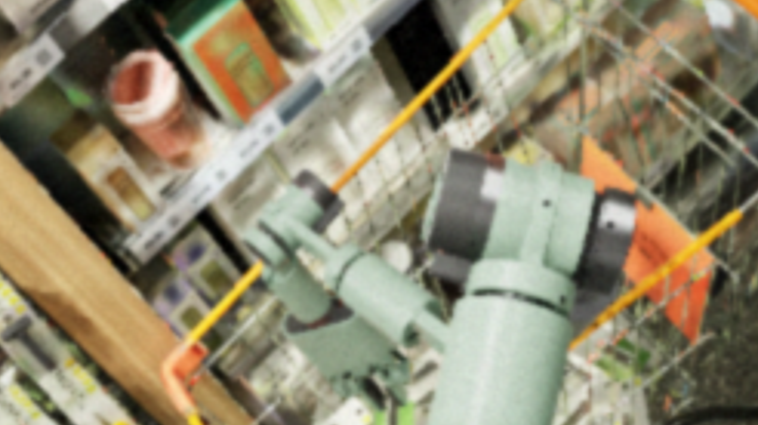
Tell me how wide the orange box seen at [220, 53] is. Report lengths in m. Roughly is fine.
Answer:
0.1 m
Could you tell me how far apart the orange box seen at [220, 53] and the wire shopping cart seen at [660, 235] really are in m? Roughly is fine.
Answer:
0.6 m
